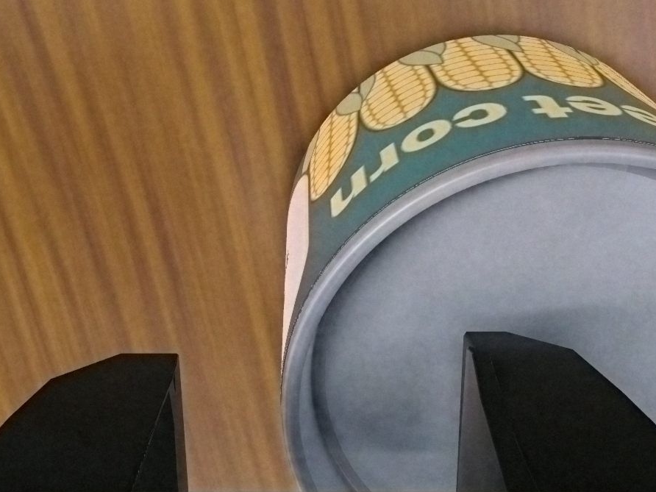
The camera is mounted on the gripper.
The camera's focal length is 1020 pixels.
Can you tell me whether the surface at (396,159) or the surface at (87,1) is closer to the camera?
surface at (396,159)
Please report the distance between the lens and the surface at (612,326). I need it in cm.
12.2
Which is the closer of the two, the surface at (151,152) or the surface at (534,284)?
surface at (534,284)
Please report the distance between the lens and the surface at (529,99). I need it in cm.
12.1
What's the distance to the surface at (412,115) from the camera position in cm?
12.9
